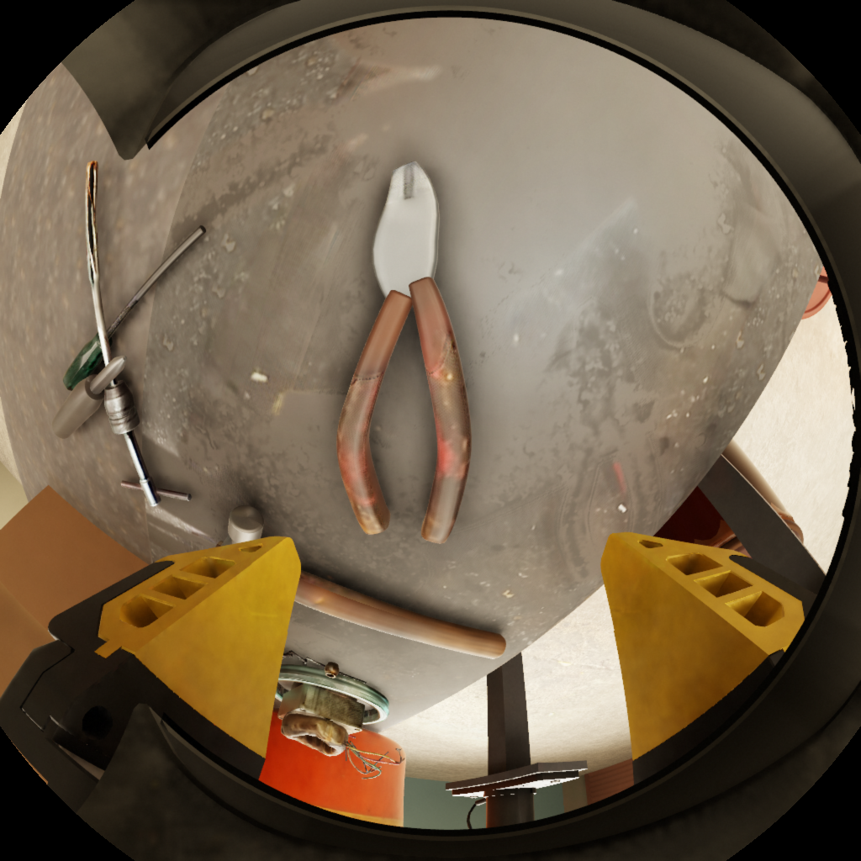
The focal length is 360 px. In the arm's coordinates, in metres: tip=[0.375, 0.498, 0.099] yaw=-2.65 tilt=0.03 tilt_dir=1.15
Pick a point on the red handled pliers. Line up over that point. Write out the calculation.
Red handled pliers: pixel (409, 261)
Going straight down, the gripper lands at: (452, 437)
Offset right in the picture ~ -0.015 m
Offset up in the picture ~ 0.074 m
Picture right, in the arm's axes = (cos(yaw), sin(yaw)) = (cos(-2.65), sin(-2.65)) = (-0.882, -0.472)
Picture up, in the arm's axes = (-sin(yaw), cos(yaw)) = (0.472, -0.882)
Move = offset right * picture right + offset up * picture up = -0.015 * (-0.882, -0.472) + 0.074 * (0.472, -0.882) = (0.048, -0.058) m
Target = tip + move = (0.375, 0.498) + (0.048, -0.058) = (0.423, 0.440) m
Distance to move = sqrt(0.048**2 + (-0.058)**2) = 0.075 m
Lined up already (within 0.02 m)? 0.075 >= 0.02, so no
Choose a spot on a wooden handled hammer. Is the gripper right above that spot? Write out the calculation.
Wooden handled hammer: pixel (458, 638)
Going straight down, the gripper lands at: (452, 437)
Offset right in the picture ~ 0.003 m
Offset up in the picture ~ -0.171 m
Picture right, in the arm's axes = (cos(yaw), sin(yaw)) = (cos(-2.65), sin(-2.65)) = (-0.882, -0.472)
Picture up, in the arm's axes = (-sin(yaw), cos(yaw)) = (0.472, -0.882)
Move = offset right * picture right + offset up * picture up = 0.003 * (-0.882, -0.472) + (-0.171) * (0.472, -0.882) = (-0.083, 0.149) m
Target = tip + move = (0.375, 0.498) + (-0.083, 0.149) = (0.292, 0.647) m
Distance to move = sqrt((-0.083)**2 + 0.149**2) = 0.171 m
Lined up (within 0.02 m)? 0.171 >= 0.02, so no
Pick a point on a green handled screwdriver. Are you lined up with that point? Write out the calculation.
Green handled screwdriver: pixel (165, 268)
Going straight down, the gripper lands at: (452, 437)
Offset right in the picture ~ -0.145 m
Offset up in the picture ~ 0.091 m
Picture right, in the arm's axes = (cos(yaw), sin(yaw)) = (cos(-2.65), sin(-2.65)) = (-0.882, -0.472)
Picture up, in the arm's axes = (-sin(yaw), cos(yaw)) = (0.472, -0.882)
Move = offset right * picture right + offset up * picture up = -0.145 * (-0.882, -0.472) + 0.091 * (0.472, -0.882) = (0.171, -0.012) m
Target = tip + move = (0.375, 0.498) + (0.171, -0.012) = (0.546, 0.486) m
Distance to move = sqrt(0.171**2 + (-0.012)**2) = 0.171 m
Lined up (within 0.02 m)? 0.171 >= 0.02, so no
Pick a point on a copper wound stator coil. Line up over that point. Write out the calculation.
Copper wound stator coil: pixel (327, 711)
Going straight down, the gripper lands at: (452, 437)
Offset right in the picture ~ -0.133 m
Offset up in the picture ~ -0.323 m
Picture right, in the arm's axes = (cos(yaw), sin(yaw)) = (cos(-2.65), sin(-2.65)) = (-0.882, -0.472)
Picture up, in the arm's axes = (-sin(yaw), cos(yaw)) = (0.472, -0.882)
Move = offset right * picture right + offset up * picture up = -0.133 * (-0.882, -0.472) + (-0.323) * (0.472, -0.882) = (-0.035, 0.348) m
Target = tip + move = (0.375, 0.498) + (-0.035, 0.348) = (0.340, 0.846) m
Distance to move = sqrt((-0.035)**2 + 0.348**2) = 0.350 m
Lined up already (within 0.02 m)? 0.350 >= 0.02, so no
